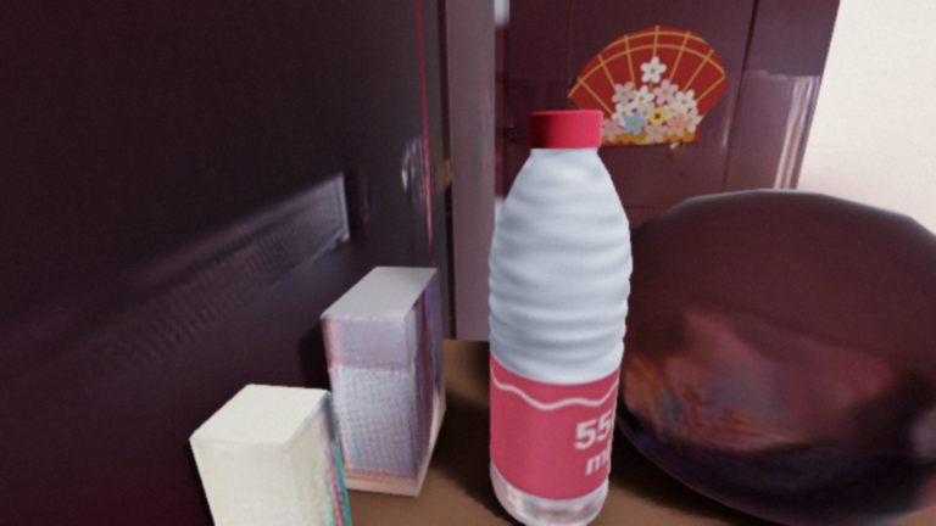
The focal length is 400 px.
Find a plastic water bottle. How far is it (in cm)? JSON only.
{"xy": [547, 337], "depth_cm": 16.4}
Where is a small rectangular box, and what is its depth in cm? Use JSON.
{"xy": [404, 384], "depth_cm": 19.9}
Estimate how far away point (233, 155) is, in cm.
16.9
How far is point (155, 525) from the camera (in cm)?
13.7
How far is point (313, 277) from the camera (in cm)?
23.5
